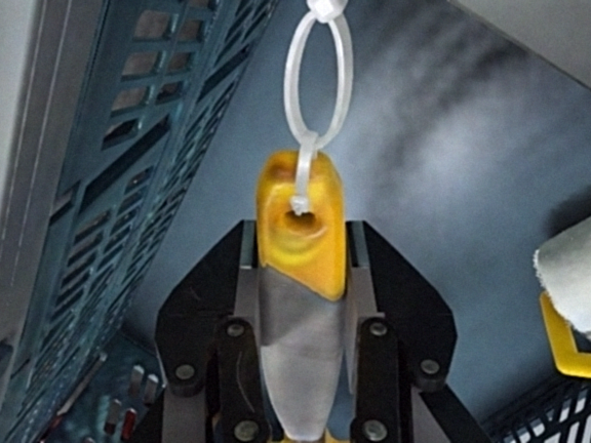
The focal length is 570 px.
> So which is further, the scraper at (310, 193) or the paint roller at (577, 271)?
It would be the paint roller.
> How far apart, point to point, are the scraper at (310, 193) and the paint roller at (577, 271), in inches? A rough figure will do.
About 5 inches, straight-line.
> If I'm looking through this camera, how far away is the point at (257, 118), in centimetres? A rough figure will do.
Somewhere near 23 centimetres.
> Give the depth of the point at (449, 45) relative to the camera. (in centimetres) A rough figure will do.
That's 19 centimetres.
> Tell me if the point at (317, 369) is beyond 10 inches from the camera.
no
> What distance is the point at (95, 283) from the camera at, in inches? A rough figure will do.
Its depth is about 7 inches.
